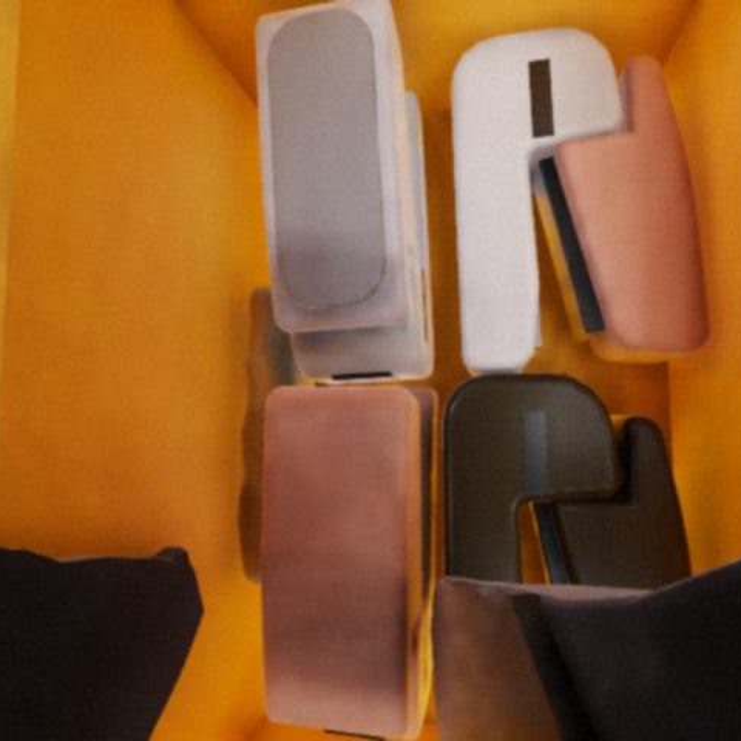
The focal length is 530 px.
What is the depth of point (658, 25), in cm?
10.2
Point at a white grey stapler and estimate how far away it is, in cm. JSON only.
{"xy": [371, 255], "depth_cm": 8.6}
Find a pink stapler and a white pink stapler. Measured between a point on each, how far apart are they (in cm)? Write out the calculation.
Pink stapler: at (343, 490), depth ~ 8.3 cm
White pink stapler: at (642, 203), depth ~ 9.6 cm
Difference across the image ~ 7.2 cm
Depth difference = 9.6 - 8.3 = 1.3 cm
Straight-line distance = sqrt(difference across the image**2 + depth difference**2) = sqrt(7.2**2 + 1.3**2) = 7.3 cm
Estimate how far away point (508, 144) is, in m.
0.101
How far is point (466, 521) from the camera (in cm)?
9.7
